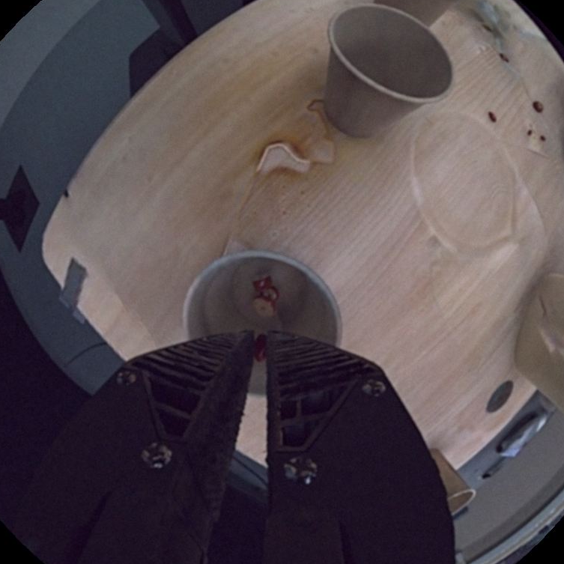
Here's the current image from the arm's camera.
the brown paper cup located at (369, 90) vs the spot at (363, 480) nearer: The spot at (363, 480).
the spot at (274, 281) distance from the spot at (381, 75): 178 mm.
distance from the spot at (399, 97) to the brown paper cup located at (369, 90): 16 mm.
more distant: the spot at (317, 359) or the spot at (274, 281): The spot at (274, 281).
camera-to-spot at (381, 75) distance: 133 mm.
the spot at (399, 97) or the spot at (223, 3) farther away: The spot at (223, 3).
